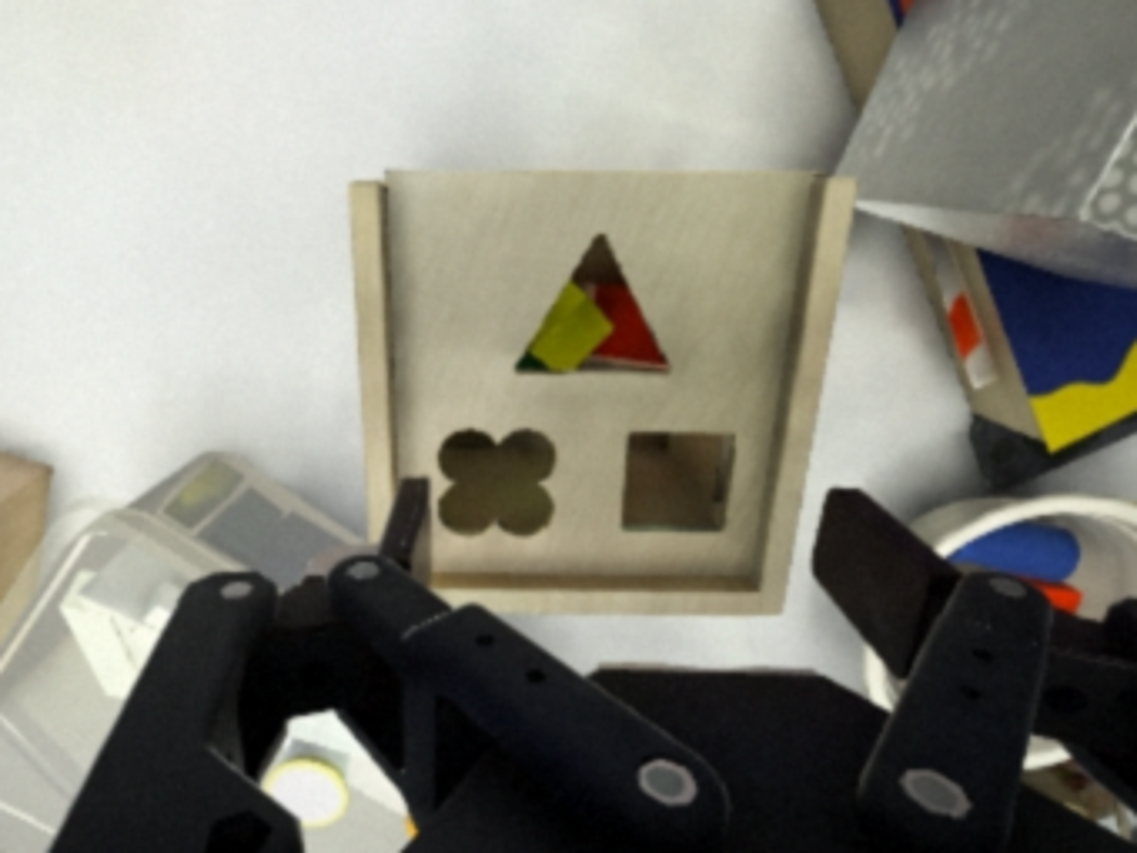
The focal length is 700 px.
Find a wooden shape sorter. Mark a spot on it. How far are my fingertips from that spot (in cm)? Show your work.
Where the fingertips would meet: pixel (613, 495), depth ≈ 16.7 cm
Wooden shape sorter: pixel (703, 463), depth ≈ 29.6 cm
Ahead = object depth − fingertip depth = 29.6 − 16.7 = 12.9 cm
Right of the fingertips ≈ 6.5 cm
Down from the fingertips ≈ -0.2 cm
Total distance = √(ahead² + right² + down²) = √(12.9² + 6.5² + (-0.2)²) = 14.4 cm
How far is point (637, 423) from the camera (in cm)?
22.6
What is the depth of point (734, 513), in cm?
23.6
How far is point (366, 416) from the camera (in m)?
0.217
